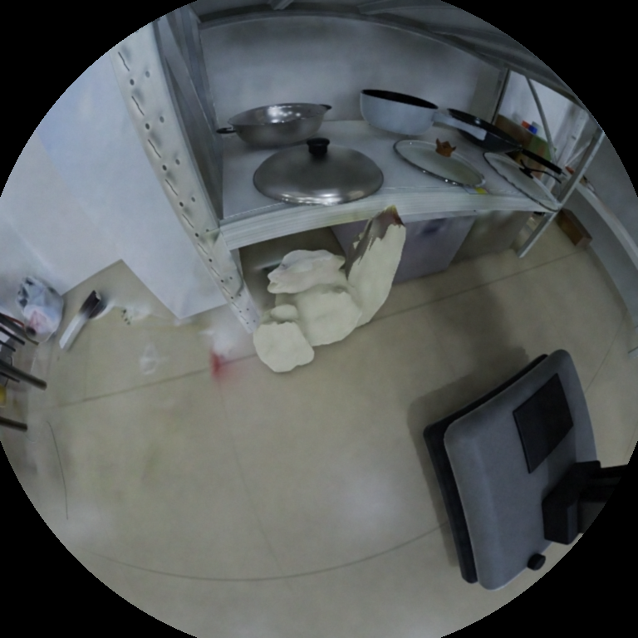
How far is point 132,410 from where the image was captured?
1.660 ft

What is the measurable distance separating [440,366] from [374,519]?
1.407 feet

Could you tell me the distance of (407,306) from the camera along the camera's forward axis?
2.142 ft

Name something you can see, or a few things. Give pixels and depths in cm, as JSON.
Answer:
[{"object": "steel pot", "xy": [285, 128], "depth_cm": 39.1}, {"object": "plastic bag", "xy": [55, 310], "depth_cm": 59.5}, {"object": "glass lid", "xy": [429, 163], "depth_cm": 39.2}, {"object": "steel lid", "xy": [321, 168], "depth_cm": 32.2}]

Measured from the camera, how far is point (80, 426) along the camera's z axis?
17.94 inches

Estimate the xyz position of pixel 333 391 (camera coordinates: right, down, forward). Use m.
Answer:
(0.035, 0.175, 0.548)

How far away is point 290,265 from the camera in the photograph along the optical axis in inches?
14.60

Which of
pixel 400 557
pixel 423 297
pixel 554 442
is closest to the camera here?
pixel 554 442

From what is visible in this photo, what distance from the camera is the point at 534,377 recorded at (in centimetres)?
35.6

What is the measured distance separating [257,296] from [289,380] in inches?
10.42

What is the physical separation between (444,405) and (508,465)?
0.829 ft

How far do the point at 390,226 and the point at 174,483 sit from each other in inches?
29.68

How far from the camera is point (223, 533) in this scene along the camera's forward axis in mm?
372

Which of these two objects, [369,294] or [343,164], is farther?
[369,294]

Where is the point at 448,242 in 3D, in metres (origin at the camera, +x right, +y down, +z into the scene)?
(0.367, -0.216, 0.576)

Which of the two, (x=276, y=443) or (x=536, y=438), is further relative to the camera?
(x=276, y=443)

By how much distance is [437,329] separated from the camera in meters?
0.618

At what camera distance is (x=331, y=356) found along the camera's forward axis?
58.8cm
